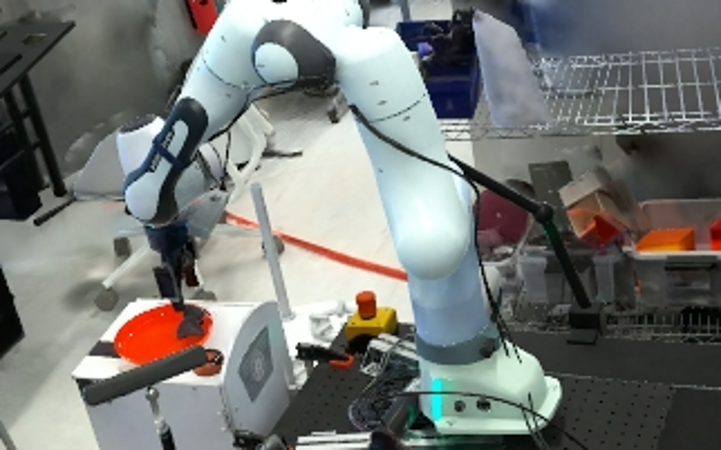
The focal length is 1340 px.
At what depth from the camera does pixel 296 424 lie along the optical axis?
7.458 ft

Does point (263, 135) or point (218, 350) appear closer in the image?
point (218, 350)

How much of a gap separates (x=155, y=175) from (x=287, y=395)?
59.8 centimetres

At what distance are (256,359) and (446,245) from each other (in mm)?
587

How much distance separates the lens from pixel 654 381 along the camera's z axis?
2233 millimetres

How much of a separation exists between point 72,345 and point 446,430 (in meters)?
2.209

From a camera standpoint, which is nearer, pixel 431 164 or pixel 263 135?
pixel 431 164

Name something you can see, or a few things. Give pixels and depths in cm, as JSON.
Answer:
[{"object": "yellow emergency stop box", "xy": [370, 316], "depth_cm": 243.1}]

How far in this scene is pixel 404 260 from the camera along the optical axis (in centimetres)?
191.3

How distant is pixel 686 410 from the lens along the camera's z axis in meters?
2.153

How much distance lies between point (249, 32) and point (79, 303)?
252.9 centimetres

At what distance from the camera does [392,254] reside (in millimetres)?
4198

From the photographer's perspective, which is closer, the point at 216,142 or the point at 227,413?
the point at 227,413

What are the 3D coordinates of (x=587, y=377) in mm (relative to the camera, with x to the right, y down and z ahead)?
(378, 255, 2266)

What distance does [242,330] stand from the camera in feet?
7.547

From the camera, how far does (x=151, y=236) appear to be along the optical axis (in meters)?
2.276

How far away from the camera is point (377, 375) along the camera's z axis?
2.345m

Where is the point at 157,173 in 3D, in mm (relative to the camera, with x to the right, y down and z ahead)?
(-314, -80, 2067)
